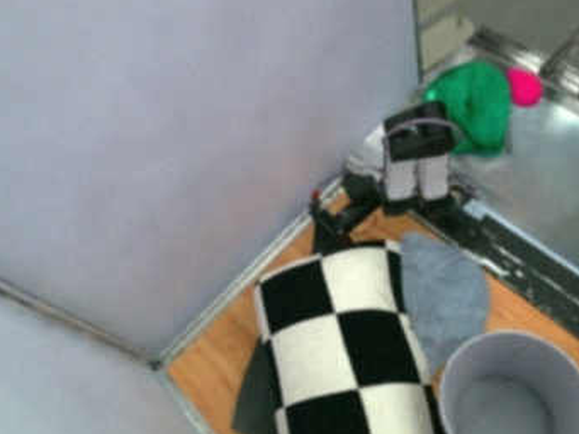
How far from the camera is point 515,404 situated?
115.9 centimetres

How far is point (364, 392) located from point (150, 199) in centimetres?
55.3

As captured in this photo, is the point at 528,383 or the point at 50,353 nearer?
the point at 50,353

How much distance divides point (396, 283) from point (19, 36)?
855 mm

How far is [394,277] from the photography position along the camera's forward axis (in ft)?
3.981

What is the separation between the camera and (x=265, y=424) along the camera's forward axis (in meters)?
1.258

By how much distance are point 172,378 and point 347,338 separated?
1.758 feet

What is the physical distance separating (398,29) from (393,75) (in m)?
0.140

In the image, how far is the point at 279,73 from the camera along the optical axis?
1133 millimetres

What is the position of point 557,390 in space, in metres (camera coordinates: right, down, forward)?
(0.504, 0.327, 1.042)

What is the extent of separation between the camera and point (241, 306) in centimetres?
141.4

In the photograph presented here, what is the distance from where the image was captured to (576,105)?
1.428 m

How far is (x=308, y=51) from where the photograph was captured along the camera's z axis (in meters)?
1.154

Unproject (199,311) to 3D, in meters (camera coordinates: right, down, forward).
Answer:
(-0.239, 0.250, 1.478)

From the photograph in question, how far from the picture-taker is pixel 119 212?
1.056 metres

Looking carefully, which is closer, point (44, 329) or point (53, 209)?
point (53, 209)

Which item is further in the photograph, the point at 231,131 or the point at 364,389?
the point at 231,131
